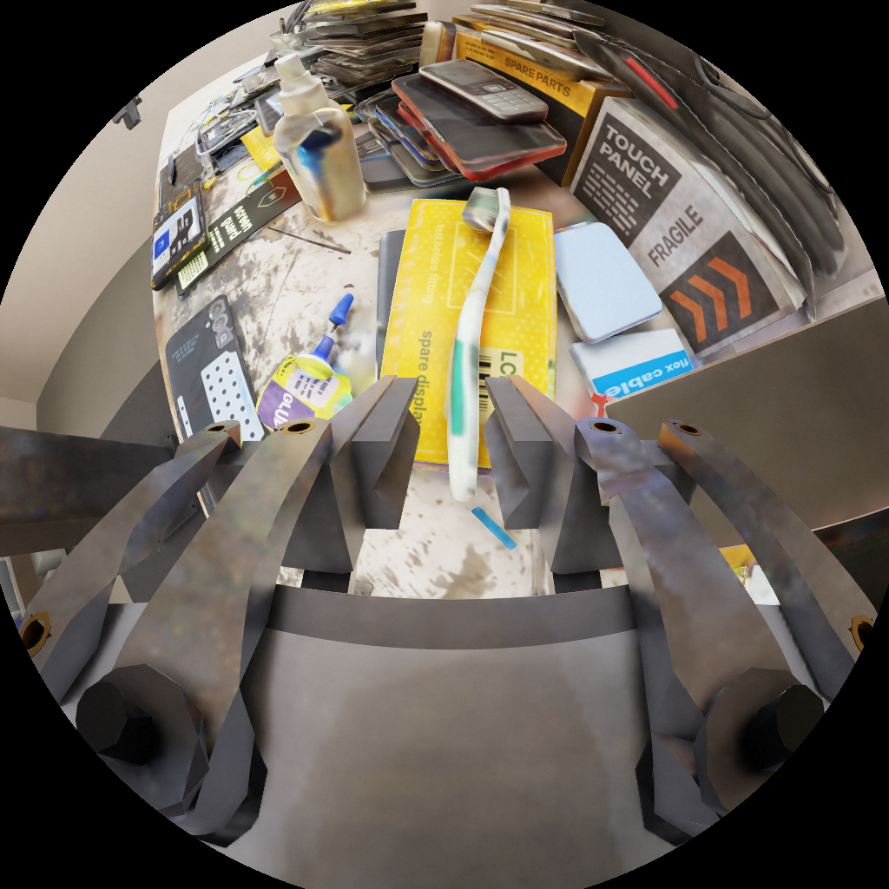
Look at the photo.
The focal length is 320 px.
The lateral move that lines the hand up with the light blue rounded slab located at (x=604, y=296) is 91 mm right.
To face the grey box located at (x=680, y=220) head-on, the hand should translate 139 mm right and 107 mm up.
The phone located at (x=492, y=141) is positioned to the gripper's right.
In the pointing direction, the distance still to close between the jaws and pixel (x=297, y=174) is 82 mm.
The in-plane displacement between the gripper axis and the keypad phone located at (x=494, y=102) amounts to 28 mm right and 188 mm up.
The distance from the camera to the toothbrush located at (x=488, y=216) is 140 mm.
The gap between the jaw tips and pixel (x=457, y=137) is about 179 mm.
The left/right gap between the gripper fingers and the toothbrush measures 19 mm right.
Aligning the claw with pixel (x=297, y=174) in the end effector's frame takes 96 mm left and 132 mm up.
